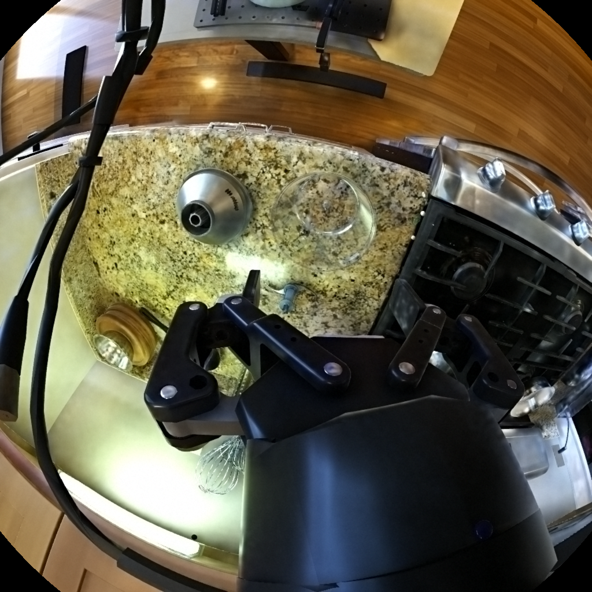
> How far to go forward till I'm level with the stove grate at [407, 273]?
The axial distance from the jaws to the stove grate at [407, 273] is 23 centimetres.
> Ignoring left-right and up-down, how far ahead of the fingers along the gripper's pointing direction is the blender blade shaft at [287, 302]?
Moving straight along its axis, the tool tip reaches the level of the blender blade shaft after 23 centimetres.
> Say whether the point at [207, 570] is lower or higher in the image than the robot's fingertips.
The point at [207, 570] is lower in the image.
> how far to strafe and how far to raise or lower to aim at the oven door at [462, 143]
The horizontal and vertical correction to target the oven door at [462, 143] is 29 centimetres to the right and 14 centimetres up.
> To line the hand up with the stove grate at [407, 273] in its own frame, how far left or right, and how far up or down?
The in-plane displacement from the gripper axis to the stove grate at [407, 273] amounts to 18 centimetres to the right and 10 centimetres down.
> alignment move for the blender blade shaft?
Relative to where the gripper currently aims, the blender blade shaft lies 3 centimetres to the left and 16 centimetres down.
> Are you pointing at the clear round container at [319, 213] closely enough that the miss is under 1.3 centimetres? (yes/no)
no
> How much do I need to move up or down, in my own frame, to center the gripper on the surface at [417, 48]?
Viewed through the wrist-mounted camera, the surface at [417, 48] is displaced vertically from the gripper's boresight by 30 centimetres up.
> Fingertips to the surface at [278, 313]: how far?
The surface at [278, 313] is located 39 centimetres from the end effector's fingertips.
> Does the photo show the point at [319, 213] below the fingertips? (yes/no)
No.
